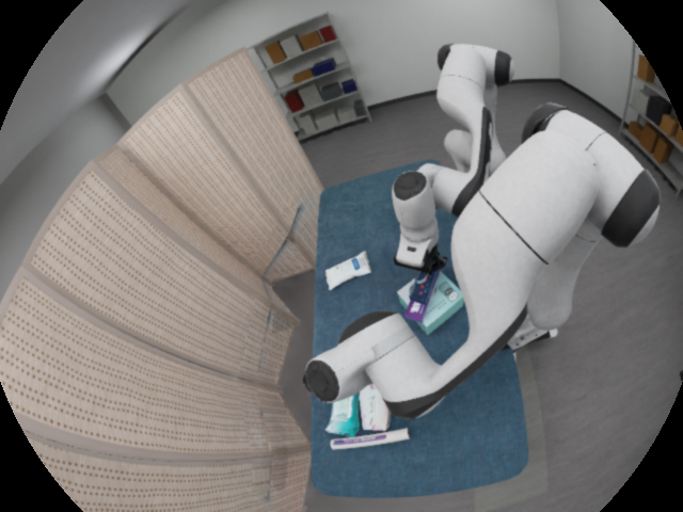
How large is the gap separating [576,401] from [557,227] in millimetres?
1645

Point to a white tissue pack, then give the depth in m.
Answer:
[335, 278], 1.040 m

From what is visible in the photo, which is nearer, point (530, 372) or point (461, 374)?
point (461, 374)

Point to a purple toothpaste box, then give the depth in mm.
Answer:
[415,307], 728 mm

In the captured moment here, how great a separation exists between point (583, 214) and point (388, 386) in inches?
12.31

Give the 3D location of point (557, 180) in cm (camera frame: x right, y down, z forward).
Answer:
(17.9, -6.2, 14.6)

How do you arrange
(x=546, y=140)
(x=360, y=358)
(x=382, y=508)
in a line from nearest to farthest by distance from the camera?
(x=546, y=140) → (x=360, y=358) → (x=382, y=508)

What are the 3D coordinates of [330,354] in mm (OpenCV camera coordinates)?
(-16, 144, 346)

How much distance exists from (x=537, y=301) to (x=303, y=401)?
157.0 centimetres

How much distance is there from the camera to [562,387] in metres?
0.924

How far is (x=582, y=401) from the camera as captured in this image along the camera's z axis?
80.7cm

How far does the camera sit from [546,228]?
6.37 inches

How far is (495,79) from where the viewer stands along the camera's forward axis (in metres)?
0.439

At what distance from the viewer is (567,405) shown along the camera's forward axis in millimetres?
848

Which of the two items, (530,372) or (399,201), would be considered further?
(530,372)

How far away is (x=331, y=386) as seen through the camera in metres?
0.321

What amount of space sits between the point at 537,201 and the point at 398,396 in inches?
11.43

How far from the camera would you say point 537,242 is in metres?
0.170

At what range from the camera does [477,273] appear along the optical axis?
0.214 meters
